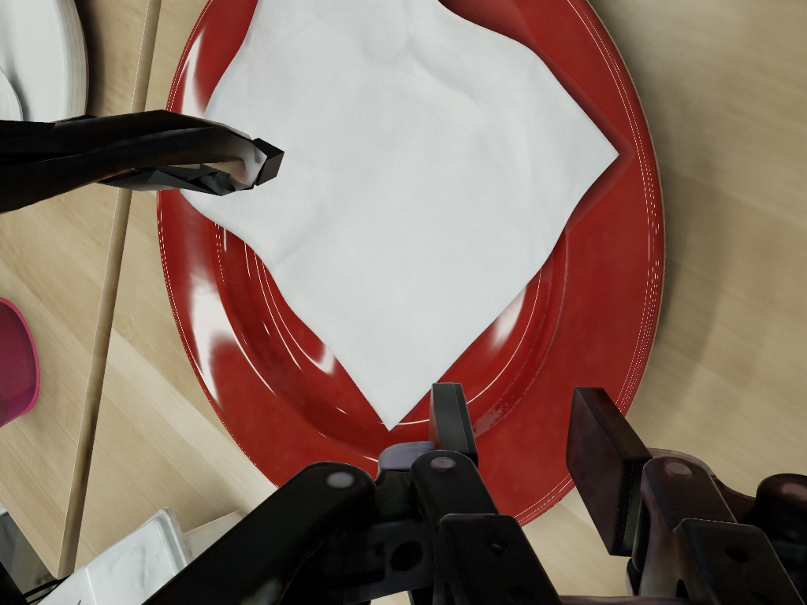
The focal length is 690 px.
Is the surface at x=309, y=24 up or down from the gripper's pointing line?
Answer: Up
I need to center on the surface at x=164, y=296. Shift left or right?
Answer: Left
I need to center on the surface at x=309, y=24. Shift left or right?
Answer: Left
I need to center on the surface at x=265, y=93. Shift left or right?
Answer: Left
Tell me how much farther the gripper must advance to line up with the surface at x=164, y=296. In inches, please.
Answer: 9.7 in
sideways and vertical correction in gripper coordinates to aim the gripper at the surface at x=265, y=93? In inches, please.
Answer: Left by 3.4 in, then up by 3.0 in
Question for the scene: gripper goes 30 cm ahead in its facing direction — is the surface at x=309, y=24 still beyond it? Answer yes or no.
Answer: No
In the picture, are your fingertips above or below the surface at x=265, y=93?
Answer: Below
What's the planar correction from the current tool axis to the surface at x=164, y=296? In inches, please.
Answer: Left by 6.5 in, then down by 1.6 in
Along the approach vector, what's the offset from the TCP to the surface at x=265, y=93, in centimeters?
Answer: 18.0 cm
